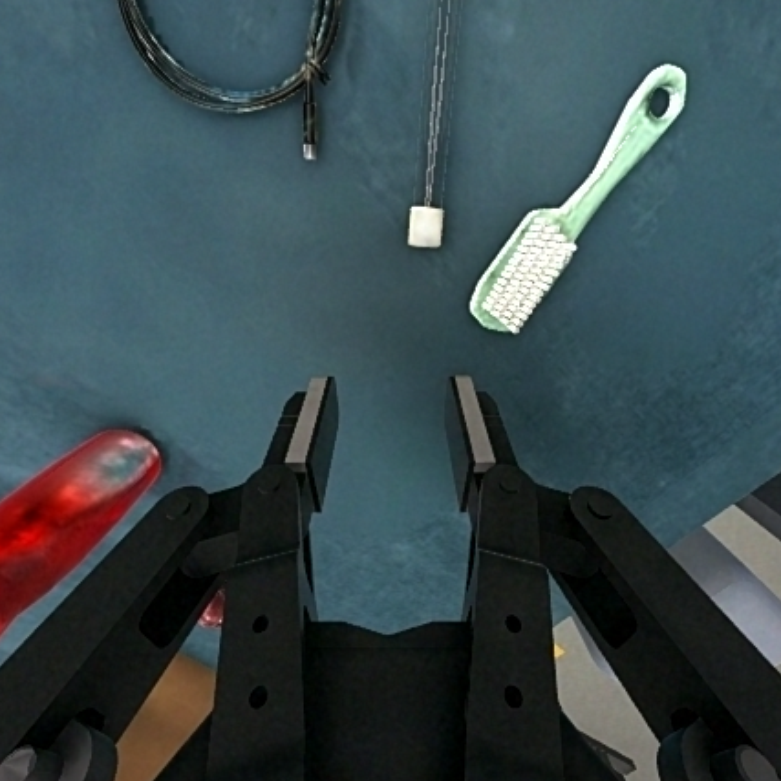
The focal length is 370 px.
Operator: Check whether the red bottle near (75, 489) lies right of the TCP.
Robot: No.
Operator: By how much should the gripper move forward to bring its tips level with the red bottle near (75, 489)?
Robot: I'd say 31 mm.
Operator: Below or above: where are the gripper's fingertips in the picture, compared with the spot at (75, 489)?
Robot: The gripper's fingertips appear above the spot at (75, 489) in the picture.
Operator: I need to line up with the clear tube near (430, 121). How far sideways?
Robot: It comes to 19 mm to the right.
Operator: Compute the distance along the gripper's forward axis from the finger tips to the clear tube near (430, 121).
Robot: Approx. 134 mm.
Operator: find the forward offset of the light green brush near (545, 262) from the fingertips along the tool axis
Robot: 116 mm.
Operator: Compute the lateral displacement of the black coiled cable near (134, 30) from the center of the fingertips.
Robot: It's 123 mm to the left.
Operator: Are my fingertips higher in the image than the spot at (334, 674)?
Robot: Yes.
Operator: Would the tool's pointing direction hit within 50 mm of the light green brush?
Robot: No.
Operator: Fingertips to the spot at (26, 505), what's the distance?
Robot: I'd put it at 199 mm.
